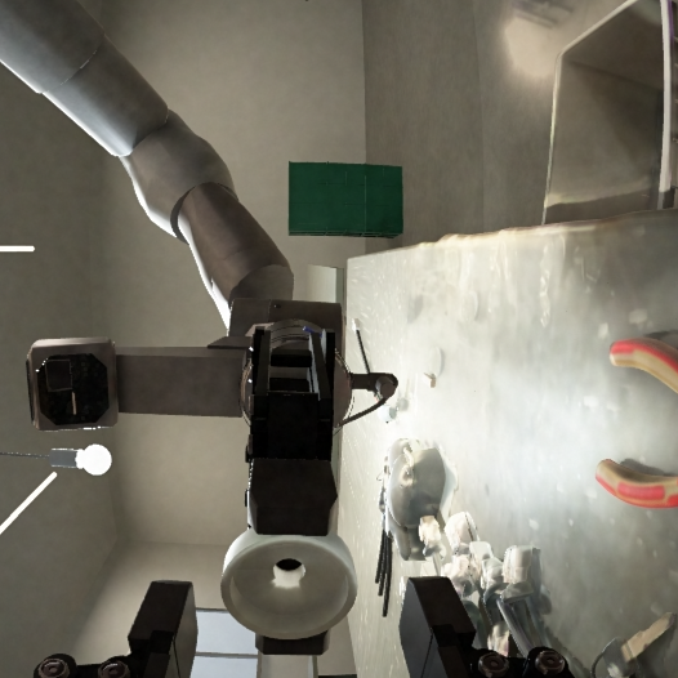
### Give me the depth of the round cap at (315, 589). Measure in millimetres. Format: JSON
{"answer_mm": 99}

### What's the range from the camera to the surface at (62, 83) in millimetres? Format: JSON
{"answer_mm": 343}

### Can you tell if the surface at (402, 553) is more than 300 millimetres away from the camera? Format: JSON
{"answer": true}

### Nearer to camera: the surface at (74, 49), or the surface at (312, 509)? Format: JSON
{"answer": "surface at (312, 509)"}

### Looking at this photo, is the surface at (379, 567) or the surface at (306, 646) farther from where the picture was taken? Format: JSON
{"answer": "surface at (379, 567)"}

